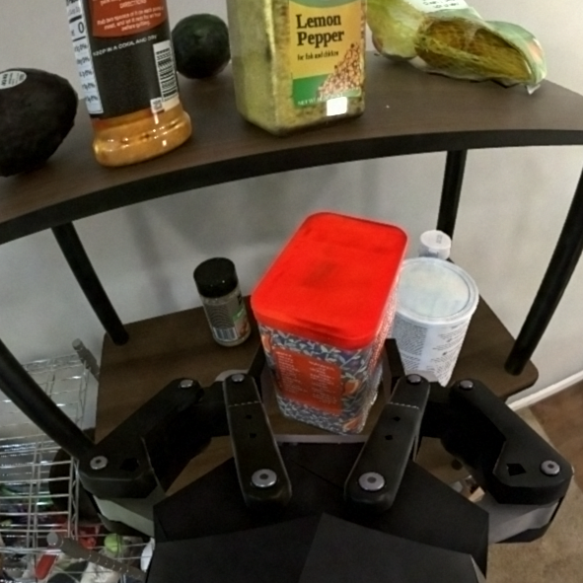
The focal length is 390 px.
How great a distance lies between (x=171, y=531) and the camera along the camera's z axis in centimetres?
7.8

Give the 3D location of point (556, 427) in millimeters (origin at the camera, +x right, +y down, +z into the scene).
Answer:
(1187, 635, 1397)

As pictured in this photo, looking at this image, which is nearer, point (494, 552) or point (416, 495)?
point (416, 495)

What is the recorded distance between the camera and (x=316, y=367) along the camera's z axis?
0.142 metres

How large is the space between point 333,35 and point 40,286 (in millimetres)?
694

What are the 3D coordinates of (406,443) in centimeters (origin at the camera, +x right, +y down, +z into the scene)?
(3.0, 4.1, 9.4)

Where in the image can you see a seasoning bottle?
(299, 57)

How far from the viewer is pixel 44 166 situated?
0.202 m

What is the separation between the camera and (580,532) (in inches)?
39.58

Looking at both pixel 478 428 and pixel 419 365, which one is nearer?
pixel 478 428

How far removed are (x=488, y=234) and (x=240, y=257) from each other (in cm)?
54.3

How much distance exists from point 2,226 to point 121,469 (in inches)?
5.51

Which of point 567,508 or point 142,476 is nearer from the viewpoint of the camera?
point 142,476

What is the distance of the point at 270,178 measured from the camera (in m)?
0.607

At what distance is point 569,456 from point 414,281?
1.562m

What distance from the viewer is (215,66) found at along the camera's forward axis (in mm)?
302

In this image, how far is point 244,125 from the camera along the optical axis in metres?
0.200

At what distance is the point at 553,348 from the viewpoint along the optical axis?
122.6 cm
